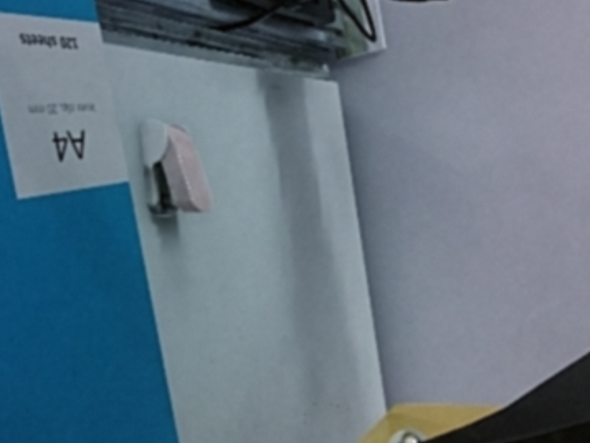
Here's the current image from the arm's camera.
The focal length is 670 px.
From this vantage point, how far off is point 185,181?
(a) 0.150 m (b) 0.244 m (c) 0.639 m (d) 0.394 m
d
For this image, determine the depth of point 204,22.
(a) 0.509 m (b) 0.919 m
a
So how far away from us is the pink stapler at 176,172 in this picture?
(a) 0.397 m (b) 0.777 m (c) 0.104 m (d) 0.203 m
a
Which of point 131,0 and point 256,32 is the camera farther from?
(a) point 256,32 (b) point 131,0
a
